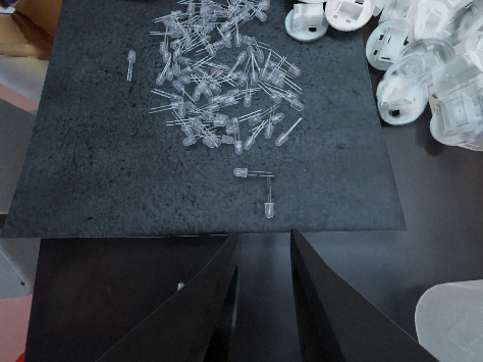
| fingertips to point <352, 145> | Right 0.06 meters; up 0.03 meters; forward 0.06 meters. |
| the grey mat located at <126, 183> from gripper fingertips | 0.11 meters. |
| gap fingertips point <450, 191> | 0.13 meters. |
| alignment offset from the gripper axis to point <258, 17> | Left 0.01 meters; up 0.10 meters. |
